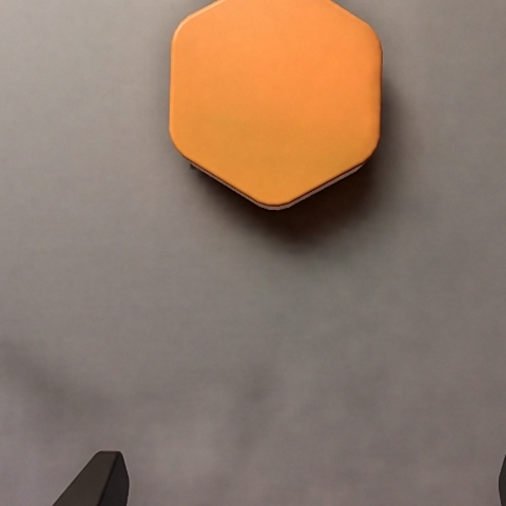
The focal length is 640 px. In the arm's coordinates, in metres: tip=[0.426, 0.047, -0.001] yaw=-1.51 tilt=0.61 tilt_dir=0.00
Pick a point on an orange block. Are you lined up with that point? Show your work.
Orange block: pixel (312, 77)
Where the gripper would land, going straight down: (305, 407)
Gap right in the image ~ 0.002 m
Gap up in the image ~ 0.077 m
Image right, in the arm's axes = (cos(yaw), sin(yaw)) = (cos(-1.51), sin(-1.51)) = (0.061, -0.998)
Image up, in the arm's axes = (-sin(yaw), cos(yaw)) = (0.998, 0.061)
Move = gap right * image right + gap up * image up = 0.002 * (0.061, -0.998) + 0.077 * (0.998, 0.061) = (0.077, 0.003) m
Target = tip + move = (0.426, 0.047) + (0.077, 0.003) = (0.503, 0.050) m
Distance to move = sqrt(0.077**2 + 0.003**2) = 0.077 m
Lined up (within 0.02 m)? 0.077 >= 0.02, so no
